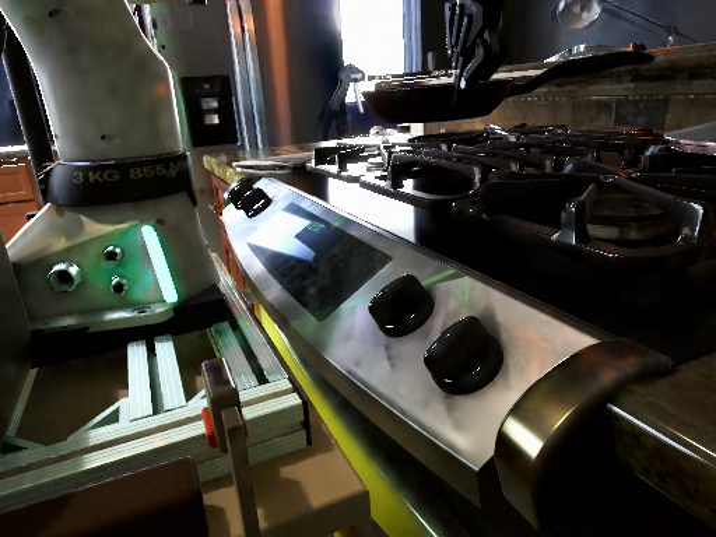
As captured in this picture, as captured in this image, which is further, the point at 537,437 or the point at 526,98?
the point at 526,98

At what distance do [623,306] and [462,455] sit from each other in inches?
5.63

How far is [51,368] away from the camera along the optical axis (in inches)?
19.58

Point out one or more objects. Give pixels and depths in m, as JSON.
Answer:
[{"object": "grate", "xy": [690, 190], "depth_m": 0.494}, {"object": "stove knob", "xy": [460, 346], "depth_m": 0.295}, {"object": "pan", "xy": [399, 104], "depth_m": 0.606}]

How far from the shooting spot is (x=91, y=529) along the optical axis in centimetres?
25.6

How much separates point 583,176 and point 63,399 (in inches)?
19.87

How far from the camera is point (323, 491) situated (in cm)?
32.1

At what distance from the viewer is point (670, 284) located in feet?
1.122

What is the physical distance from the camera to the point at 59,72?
1.335 feet

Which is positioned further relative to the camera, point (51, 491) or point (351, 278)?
point (351, 278)

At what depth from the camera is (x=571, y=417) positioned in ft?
0.749

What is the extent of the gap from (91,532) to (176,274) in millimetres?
254

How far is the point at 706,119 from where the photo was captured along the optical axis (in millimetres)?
771

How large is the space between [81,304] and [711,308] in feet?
1.599

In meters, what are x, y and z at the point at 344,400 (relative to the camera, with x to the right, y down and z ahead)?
(-0.015, 0.154, 0.582)

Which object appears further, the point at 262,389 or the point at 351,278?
the point at 351,278

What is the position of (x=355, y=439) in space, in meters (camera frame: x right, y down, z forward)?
(-0.002, 0.177, 0.518)

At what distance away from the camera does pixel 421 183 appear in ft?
2.468
